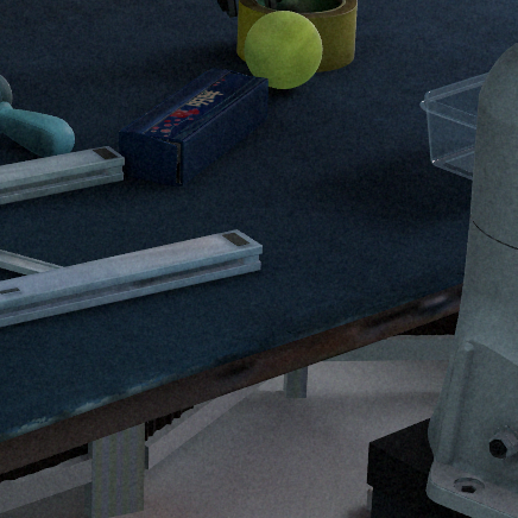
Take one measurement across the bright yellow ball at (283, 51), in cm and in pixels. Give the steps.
Real size ≈ 6.4 cm
Endpoints: (283, 10), (283, 88)
Size in the image = 88 − 10 = 78 px
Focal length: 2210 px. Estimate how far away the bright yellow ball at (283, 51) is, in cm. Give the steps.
Depth = focal length × real size ÷ size in the image = 2210 × 6.4 ÷ 78 = 181.3 cm
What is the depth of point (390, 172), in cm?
167.7
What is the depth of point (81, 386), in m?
1.343
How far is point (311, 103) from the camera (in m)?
1.816
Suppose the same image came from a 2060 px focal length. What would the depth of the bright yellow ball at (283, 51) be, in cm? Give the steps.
Depth = focal length × real size ÷ size in the image = 2060 × 6.4 ÷ 78 = 169.0 cm
